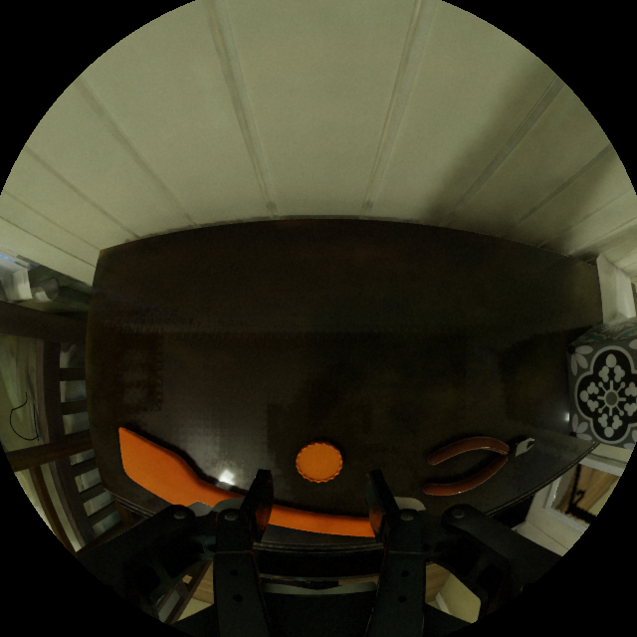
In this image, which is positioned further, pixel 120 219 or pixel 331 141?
pixel 120 219

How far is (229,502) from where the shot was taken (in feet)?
0.241

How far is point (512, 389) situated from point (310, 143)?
0.808 feet

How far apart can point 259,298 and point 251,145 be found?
10.5 centimetres

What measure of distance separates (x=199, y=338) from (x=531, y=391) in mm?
295

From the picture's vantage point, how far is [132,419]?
147 millimetres

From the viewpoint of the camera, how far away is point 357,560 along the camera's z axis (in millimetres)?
403

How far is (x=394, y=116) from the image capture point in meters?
0.094

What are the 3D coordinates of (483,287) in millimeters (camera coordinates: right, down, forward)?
(139, -27, 164)

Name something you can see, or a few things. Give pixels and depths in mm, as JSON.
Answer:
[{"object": "orange spatula", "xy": [180, 480], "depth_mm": 131}, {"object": "side cutters", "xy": [465, 486], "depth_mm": 129}]

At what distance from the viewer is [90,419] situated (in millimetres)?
145

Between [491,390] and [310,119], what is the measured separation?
23.1cm

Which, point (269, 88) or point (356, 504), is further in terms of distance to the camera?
point (356, 504)

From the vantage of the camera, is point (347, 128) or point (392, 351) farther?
point (392, 351)

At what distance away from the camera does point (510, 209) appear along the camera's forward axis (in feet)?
0.505

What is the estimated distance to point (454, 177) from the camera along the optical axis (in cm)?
13.4

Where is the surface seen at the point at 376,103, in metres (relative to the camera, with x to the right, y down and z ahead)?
(0.031, -0.113, 0.084)

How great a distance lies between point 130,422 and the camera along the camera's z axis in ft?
0.482
